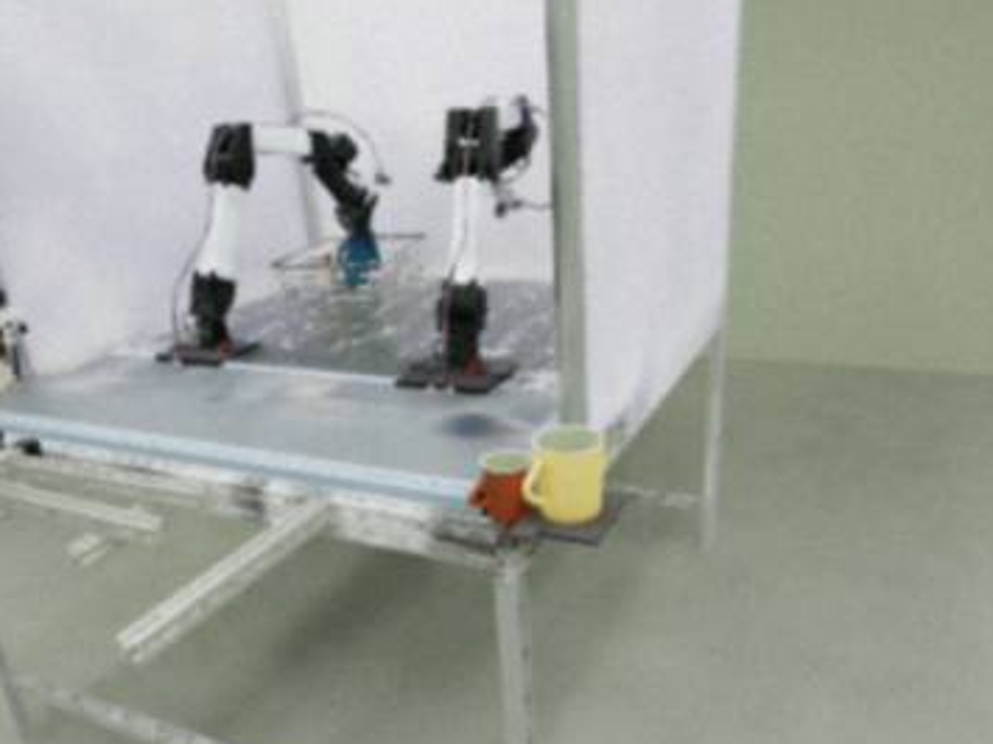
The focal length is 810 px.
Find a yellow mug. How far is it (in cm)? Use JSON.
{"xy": [560, 457], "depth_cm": 91.9}
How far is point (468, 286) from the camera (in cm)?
143.8
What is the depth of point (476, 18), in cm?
202.6
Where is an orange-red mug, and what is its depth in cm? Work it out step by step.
Position in the image: (499, 499)
Endpoints: (498, 519), (502, 450)
Size in the image = √((502 − 498)² + (519 − 450)²) = 69 px
True size ≈ 8.9 cm
Distance from the camera = focal length × true size ÷ size in the image = 810 × 8.9 ÷ 69 = 104.5 cm
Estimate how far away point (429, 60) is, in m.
2.122
